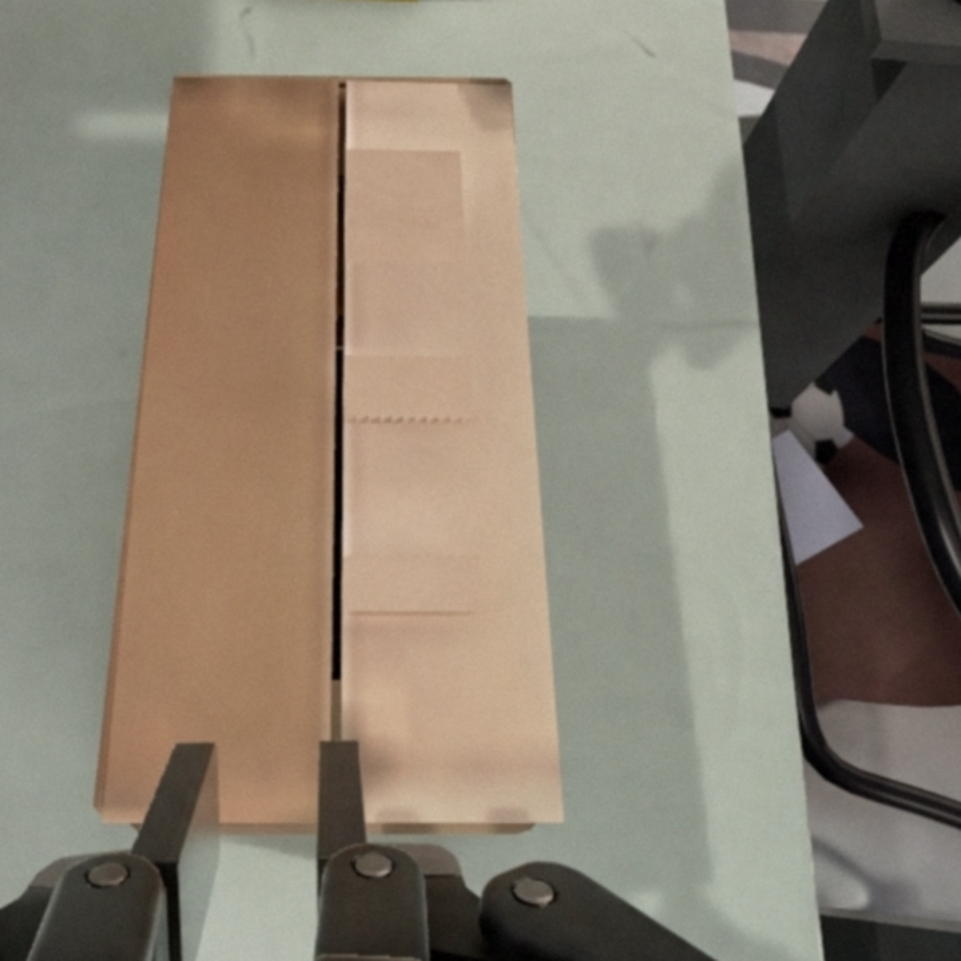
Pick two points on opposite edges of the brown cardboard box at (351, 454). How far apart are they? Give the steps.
Actual size ≈ 10.5 cm
Opposite edges: (131, 454), (537, 454)
Apparent size = 537 - 131 = 406 px
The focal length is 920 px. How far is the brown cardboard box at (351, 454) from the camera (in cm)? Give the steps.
Distance = focal length * actual size / apparent size = 920 * 10.5 / 406 = 23.8 cm
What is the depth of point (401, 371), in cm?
24.9
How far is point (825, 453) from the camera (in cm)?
95.6
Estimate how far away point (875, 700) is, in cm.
86.5
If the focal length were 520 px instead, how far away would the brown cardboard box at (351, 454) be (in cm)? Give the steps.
Distance = focal length * actual size / apparent size = 520 * 10.5 / 406 = 13.4 cm
